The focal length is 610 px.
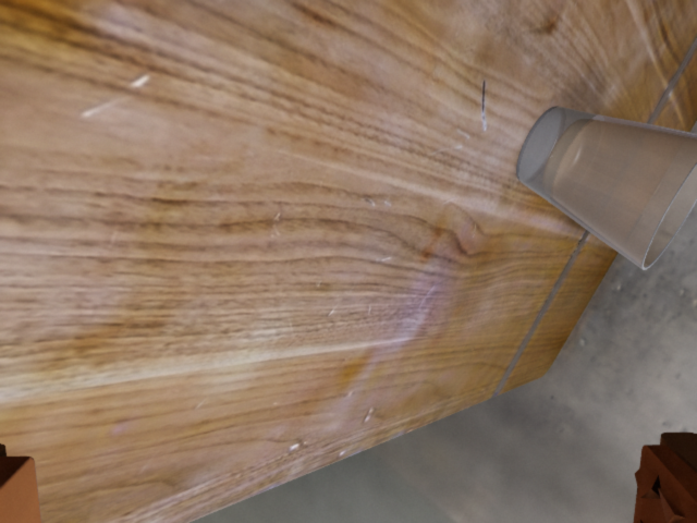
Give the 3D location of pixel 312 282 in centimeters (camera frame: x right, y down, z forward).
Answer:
(-1.9, 1.1, 31.3)

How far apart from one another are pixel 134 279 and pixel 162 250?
15 millimetres

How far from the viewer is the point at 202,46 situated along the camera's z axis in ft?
0.643

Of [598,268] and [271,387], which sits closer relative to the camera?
[271,387]

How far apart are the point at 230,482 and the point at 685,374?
69.9 cm

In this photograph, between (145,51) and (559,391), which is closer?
(145,51)

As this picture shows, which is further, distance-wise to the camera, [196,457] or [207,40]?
[196,457]

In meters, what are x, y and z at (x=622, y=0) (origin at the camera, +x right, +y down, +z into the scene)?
(0.193, -0.184, 0.431)

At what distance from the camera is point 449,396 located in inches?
23.41

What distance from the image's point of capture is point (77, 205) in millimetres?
191

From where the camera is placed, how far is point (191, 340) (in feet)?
0.866

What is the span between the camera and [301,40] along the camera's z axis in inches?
8.91

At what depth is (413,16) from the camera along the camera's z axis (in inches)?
10.55

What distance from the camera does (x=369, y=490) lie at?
1.073 meters

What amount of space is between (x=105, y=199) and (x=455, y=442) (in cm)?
88.9

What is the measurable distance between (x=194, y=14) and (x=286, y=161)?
7.7cm

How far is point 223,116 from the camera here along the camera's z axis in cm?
21.7
